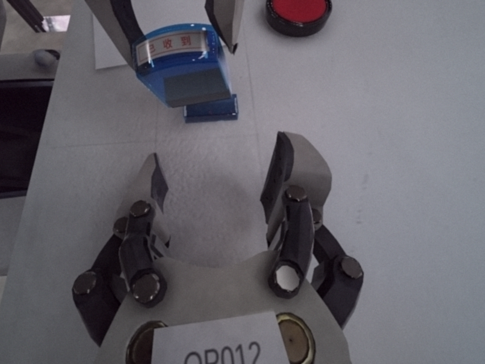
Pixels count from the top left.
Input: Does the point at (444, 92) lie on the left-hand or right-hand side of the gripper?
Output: Right.
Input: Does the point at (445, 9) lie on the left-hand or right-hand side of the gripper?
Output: Right.
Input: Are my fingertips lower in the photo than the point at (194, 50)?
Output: Yes.
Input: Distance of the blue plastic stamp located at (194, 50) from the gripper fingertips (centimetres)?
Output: ~5.8 centimetres.
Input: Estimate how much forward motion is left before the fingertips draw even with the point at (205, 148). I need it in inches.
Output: ~1.3 inches.
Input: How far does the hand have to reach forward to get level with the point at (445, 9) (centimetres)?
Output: ~17.4 centimetres.
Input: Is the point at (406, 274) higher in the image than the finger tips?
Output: No.
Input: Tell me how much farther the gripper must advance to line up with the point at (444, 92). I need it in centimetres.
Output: ~7.3 centimetres.
